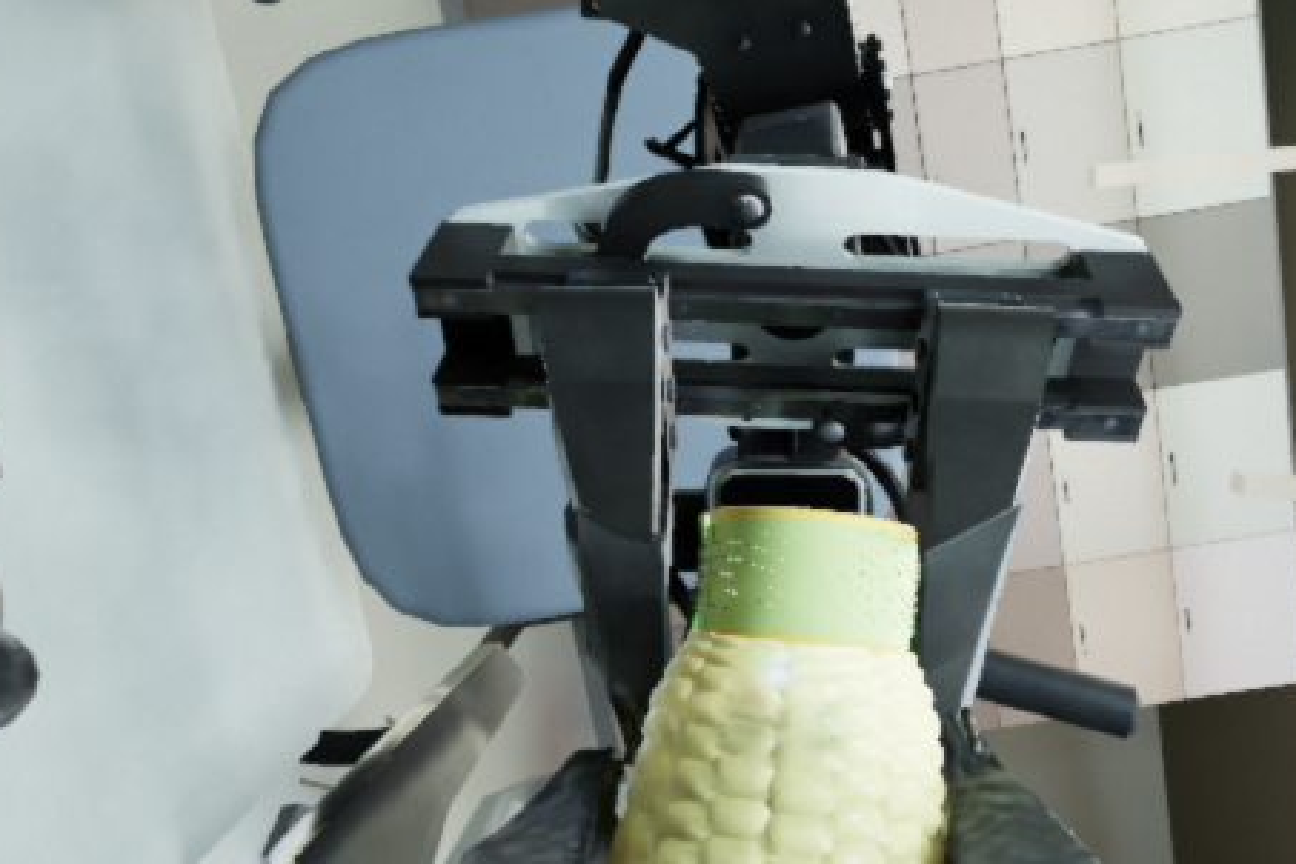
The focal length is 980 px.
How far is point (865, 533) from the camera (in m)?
0.10
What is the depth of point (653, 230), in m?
0.19
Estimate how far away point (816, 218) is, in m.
0.20
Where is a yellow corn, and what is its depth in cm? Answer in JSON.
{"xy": [771, 768], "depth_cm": 9.5}
